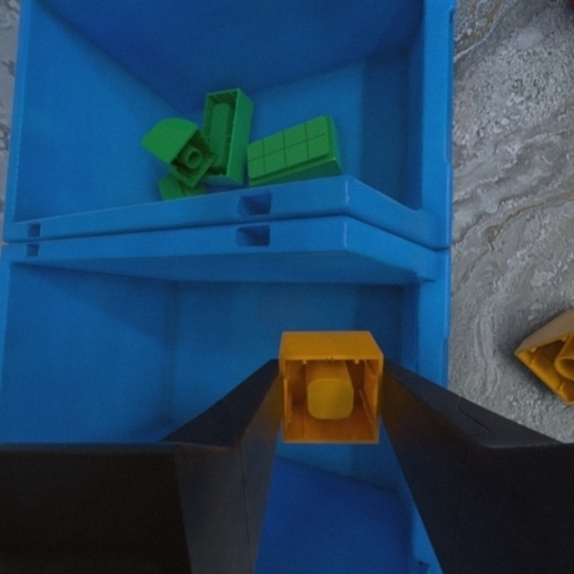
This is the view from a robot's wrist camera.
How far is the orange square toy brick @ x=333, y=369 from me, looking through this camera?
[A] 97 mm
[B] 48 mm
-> [A]
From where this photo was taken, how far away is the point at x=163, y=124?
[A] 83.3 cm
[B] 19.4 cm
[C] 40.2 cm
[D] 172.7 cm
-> [B]
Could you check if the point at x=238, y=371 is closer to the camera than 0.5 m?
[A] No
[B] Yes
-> [B]
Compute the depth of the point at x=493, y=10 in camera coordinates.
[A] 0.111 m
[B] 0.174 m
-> [B]
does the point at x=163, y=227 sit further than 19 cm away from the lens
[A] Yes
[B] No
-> [B]
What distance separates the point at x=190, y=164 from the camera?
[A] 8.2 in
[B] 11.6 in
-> [A]
